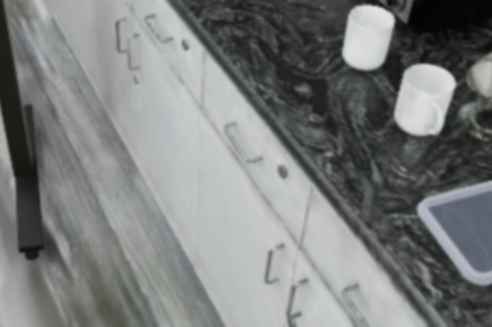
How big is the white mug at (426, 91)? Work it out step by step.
Real size ≈ 11.3 cm
Endpoints: (415, 134), (433, 65)
Size in pixels = √((433 - 415)² + (134 - 65)²) = 71 px
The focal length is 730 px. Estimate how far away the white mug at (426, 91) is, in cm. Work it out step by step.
Depth = focal length × real size / size in pixels = 730 × 11.3 / 71 = 116.2 cm
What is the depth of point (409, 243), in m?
1.004
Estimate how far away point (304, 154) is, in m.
1.141
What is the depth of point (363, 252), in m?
1.066
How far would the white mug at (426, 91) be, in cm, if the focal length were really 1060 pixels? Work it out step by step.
Depth = focal length × real size / size in pixels = 1060 × 11.3 / 71 = 168.7 cm
